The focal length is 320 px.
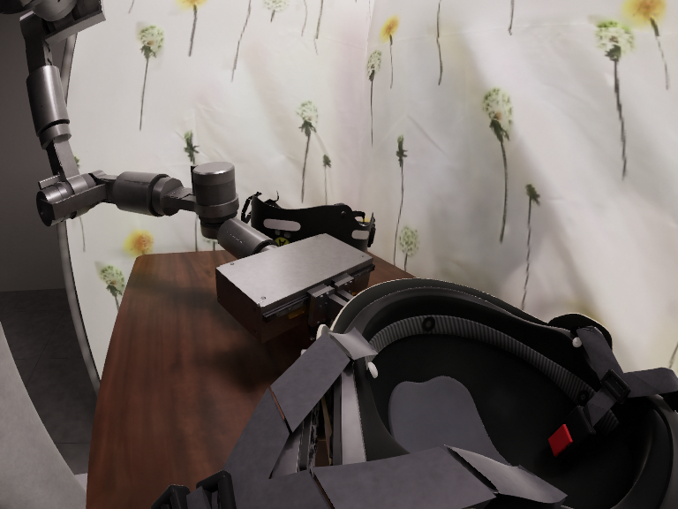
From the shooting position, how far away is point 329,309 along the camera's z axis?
31.7cm

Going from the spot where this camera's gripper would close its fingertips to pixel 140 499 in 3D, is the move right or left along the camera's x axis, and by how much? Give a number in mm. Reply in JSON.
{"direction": "left", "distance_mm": 143}

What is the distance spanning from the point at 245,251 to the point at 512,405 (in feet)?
1.08

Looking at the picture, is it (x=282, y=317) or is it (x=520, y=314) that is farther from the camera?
(x=282, y=317)

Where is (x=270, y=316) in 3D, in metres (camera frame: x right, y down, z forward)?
(-0.060, 0.055, 0.274)

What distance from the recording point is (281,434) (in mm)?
72

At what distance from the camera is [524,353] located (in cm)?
22.8

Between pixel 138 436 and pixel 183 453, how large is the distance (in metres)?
0.05

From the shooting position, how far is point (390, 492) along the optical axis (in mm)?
51

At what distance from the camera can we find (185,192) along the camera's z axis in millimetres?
445

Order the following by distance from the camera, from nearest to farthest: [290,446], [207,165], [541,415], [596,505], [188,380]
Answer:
[290,446]
[596,505]
[541,415]
[188,380]
[207,165]

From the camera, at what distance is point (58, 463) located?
0.763 ft

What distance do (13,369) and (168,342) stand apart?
21.1cm

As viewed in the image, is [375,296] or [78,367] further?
[78,367]

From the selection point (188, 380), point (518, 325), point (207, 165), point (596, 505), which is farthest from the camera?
point (207, 165)

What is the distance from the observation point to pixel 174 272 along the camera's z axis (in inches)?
23.26

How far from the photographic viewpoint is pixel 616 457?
0.12 metres

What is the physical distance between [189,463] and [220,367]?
0.462 ft

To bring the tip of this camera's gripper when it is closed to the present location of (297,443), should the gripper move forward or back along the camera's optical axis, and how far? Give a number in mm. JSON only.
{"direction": "back", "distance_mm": 45}

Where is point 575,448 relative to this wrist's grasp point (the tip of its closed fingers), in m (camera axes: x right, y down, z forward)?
(0.159, 0.079, 0.020)

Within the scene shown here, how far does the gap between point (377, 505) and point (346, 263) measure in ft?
1.02

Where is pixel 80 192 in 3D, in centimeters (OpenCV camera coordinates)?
(-44.6, -10.7, 41.8)

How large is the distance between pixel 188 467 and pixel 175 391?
0.10 metres

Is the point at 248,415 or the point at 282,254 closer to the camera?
the point at 248,415

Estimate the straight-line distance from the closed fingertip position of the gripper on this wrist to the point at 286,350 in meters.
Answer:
0.29

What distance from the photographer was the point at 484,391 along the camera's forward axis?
0.787 feet

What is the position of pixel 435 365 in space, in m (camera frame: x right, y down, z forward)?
(0.083, 0.096, 0.256)
